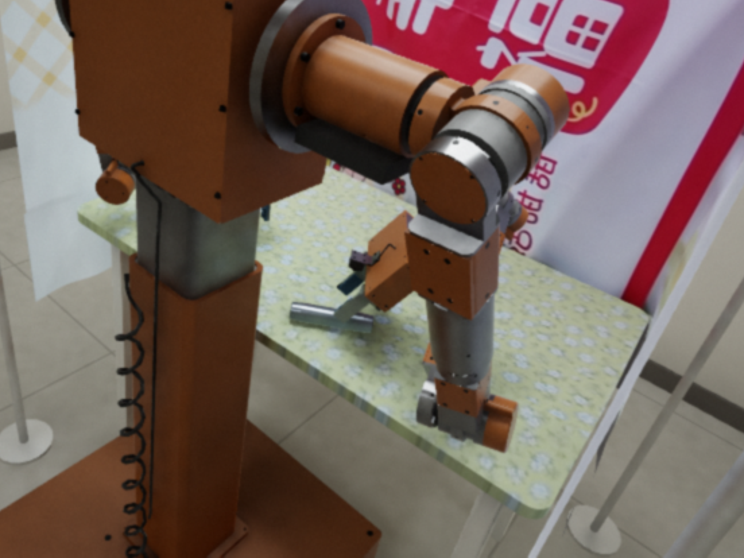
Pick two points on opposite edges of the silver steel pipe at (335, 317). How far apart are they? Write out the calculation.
True size ≈ 14.0 cm
Edges: (290, 310), (373, 324)
Size in pixels = √((373 − 290)² + (324 − 310)²) = 84 px
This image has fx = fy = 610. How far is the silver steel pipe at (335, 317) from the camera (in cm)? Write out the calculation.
Depth = focal length × true size / size in pixels = 610 × 14.0 / 84 = 101.7 cm
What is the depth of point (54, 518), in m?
1.178
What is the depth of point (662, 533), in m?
1.660
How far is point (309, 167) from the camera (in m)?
0.733
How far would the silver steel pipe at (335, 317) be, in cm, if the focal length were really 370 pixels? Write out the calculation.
Depth = focal length × true size / size in pixels = 370 × 14.0 / 84 = 61.7 cm
